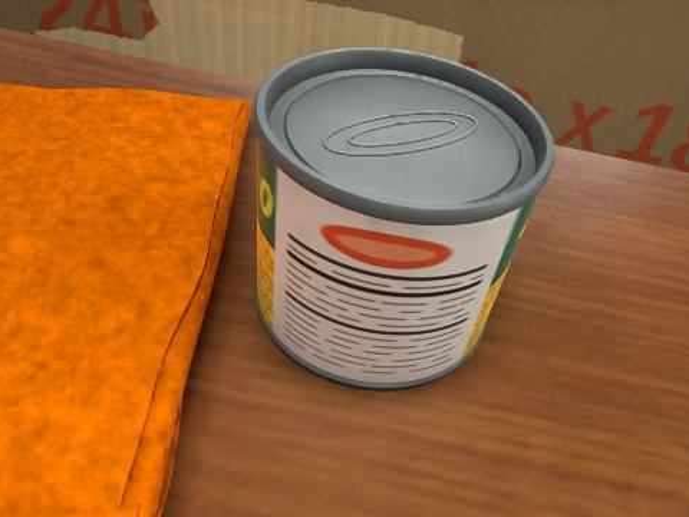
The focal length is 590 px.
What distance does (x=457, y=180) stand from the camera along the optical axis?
0.116m

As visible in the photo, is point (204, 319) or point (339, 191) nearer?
point (339, 191)

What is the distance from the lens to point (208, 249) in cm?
15.5

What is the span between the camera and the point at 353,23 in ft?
0.750

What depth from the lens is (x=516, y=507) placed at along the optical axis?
0.404ft

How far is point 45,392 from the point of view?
12.0cm

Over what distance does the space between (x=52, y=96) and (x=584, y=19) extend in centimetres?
18.5

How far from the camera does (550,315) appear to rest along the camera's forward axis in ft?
0.540

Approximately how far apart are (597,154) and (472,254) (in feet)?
0.486

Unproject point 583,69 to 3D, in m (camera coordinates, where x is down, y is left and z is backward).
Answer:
(-0.073, -0.092, -0.220)

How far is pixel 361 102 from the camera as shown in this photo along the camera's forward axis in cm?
13.4

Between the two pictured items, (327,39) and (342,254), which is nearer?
(342,254)

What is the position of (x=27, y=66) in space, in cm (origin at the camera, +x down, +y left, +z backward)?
(-7.2, 11.9, -23.0)

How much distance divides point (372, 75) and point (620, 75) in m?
0.126

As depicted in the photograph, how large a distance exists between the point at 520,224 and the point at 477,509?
0.061 metres

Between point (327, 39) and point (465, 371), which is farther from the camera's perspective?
point (327, 39)

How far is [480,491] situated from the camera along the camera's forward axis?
4.92 inches
